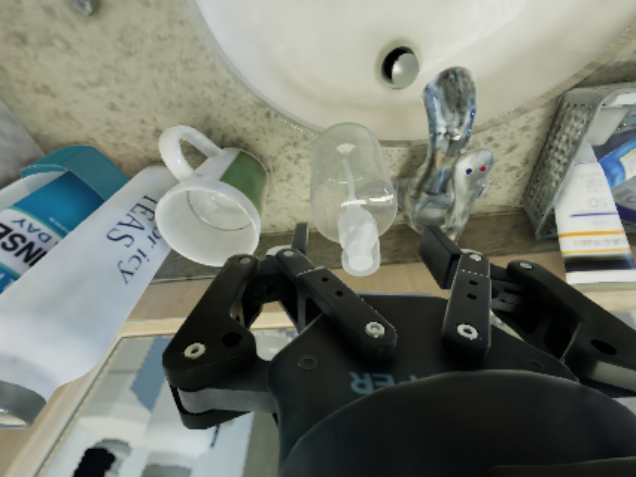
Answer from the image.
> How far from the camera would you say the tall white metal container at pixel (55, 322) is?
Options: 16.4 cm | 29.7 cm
16.4 cm
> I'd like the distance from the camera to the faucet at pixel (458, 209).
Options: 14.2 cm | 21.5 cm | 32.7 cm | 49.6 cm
21.5 cm
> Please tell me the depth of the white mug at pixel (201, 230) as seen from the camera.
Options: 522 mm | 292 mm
292 mm
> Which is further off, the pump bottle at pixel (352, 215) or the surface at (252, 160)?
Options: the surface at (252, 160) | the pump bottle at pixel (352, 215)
the surface at (252, 160)
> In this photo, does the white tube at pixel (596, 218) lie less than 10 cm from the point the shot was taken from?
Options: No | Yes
No
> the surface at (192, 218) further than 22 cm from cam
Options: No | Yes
Yes
